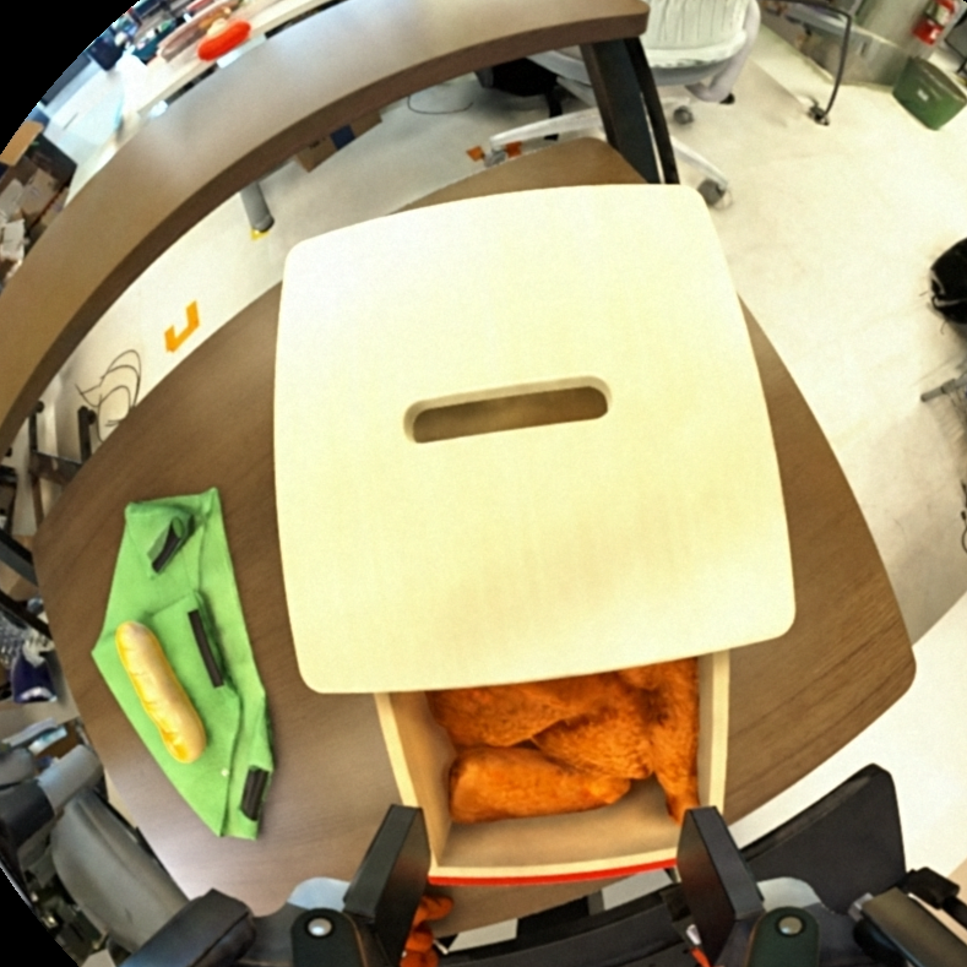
### what in-plane offset gets the end effector aligned with the wooden drawer box at 452,446 in the wrist cam view
Options: 2.7 centimeters to the right, 9.7 centimeters up | 2.7 centimeters to the right, 9.7 centimeters down | 2.7 centimeters to the left, 9.7 centimeters down | 2.7 centimeters to the left, 9.7 centimeters up
2.7 centimeters to the left, 9.7 centimeters up

### the 3d offset from hand to the green cloth at 170,568 in hand frame
Options: 25.0 centimeters to the right, 3.9 centimeters up, 12.7 centimeters forward | 25.0 centimeters to the left, 3.9 centimeters down, 12.7 centimeters forward | 25.0 centimeters to the left, 3.9 centimeters up, 12.7 centimeters forward | 25.0 centimeters to the right, 3.9 centimeters down, 12.7 centimeters forward
25.0 centimeters to the left, 3.9 centimeters up, 12.7 centimeters forward

### Moving forward 3.8 centimeters along where it's aimed, does the hand stay short of the wooden drawer box at 452,446?
Options: No | Yes
No

### How far do the arm's fingertips sit from the yellow toy bread at 139,656?
Options: 27.7 centimeters | 16.3 centimeters
27.7 centimeters

